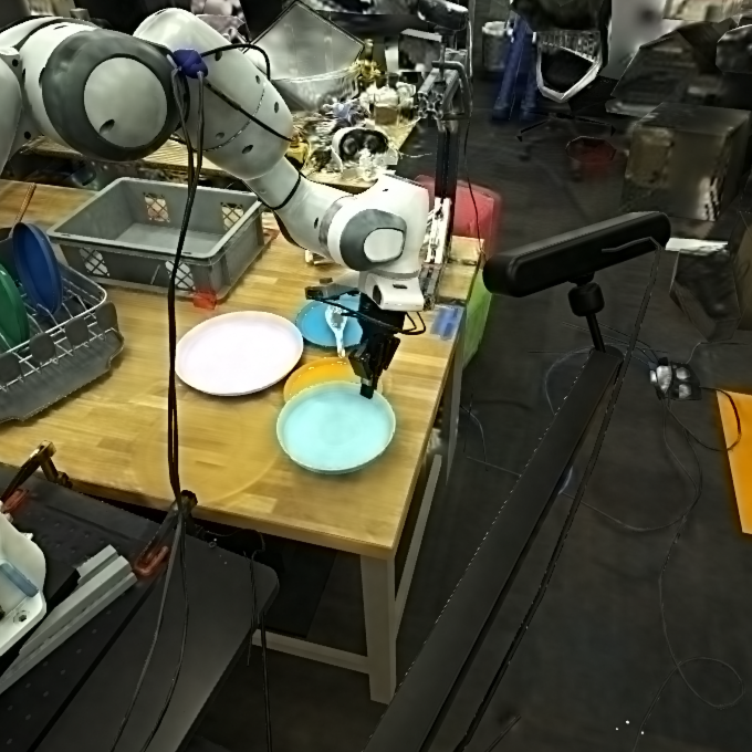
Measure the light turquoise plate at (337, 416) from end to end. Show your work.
Real size ≈ 18.7 cm
Endpoints: (276, 427), (395, 427)
Apparent size = 395 - 276 = 119 px
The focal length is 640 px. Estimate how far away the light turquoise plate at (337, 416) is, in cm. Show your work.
Depth = focal length × real size / apparent size = 640 × 18.7 / 119 = 100.6 cm
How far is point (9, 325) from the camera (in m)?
1.205
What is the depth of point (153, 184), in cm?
156.8
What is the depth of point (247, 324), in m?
1.321
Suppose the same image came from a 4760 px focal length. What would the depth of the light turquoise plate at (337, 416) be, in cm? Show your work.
Depth = focal length × real size / apparent size = 4760 × 18.7 / 119 = 748.0 cm
